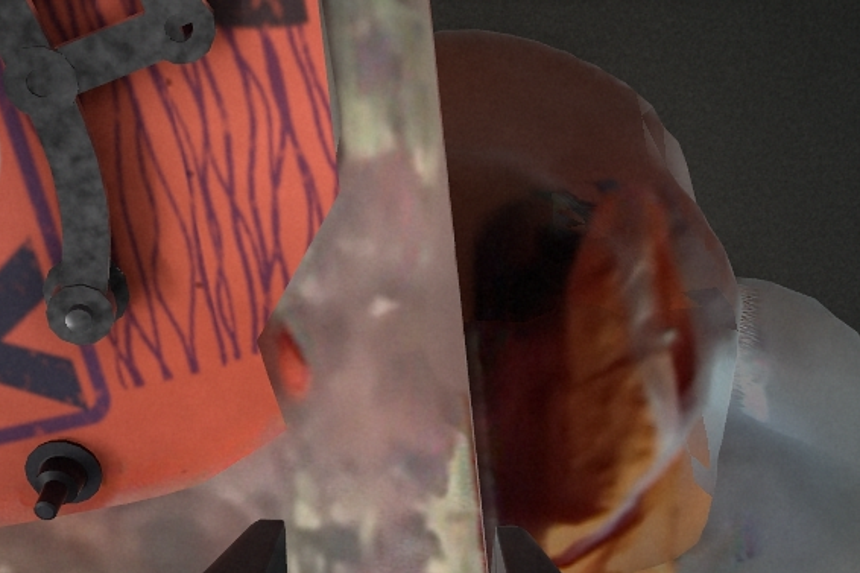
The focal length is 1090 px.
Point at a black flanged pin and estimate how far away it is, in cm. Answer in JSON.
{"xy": [55, 476], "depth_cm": 20.0}
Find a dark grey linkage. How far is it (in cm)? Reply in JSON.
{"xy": [81, 184], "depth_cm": 16.9}
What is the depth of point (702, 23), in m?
0.919
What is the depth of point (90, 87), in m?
0.163
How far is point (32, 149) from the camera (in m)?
0.176
